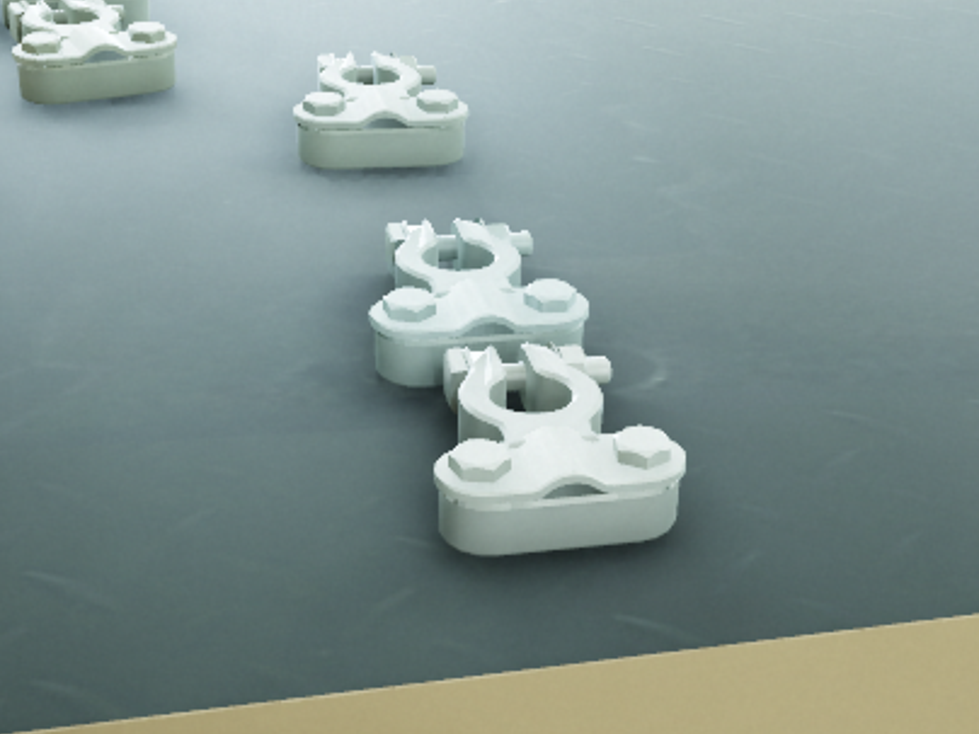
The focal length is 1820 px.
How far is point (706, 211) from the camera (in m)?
0.486
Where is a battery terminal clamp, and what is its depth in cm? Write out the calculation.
Location: (493, 497)
Endpoints: (446, 453), (668, 440)
Size in pixels = sqrt((668 - 446)^2 + (453 - 440)^2) = 222 px
True size: about 4.2 cm
Distance = focal length * true size / size in pixels = 1820 * 4.2 / 222 = 34.4 cm
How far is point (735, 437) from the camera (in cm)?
38.1
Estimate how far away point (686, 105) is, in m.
0.559
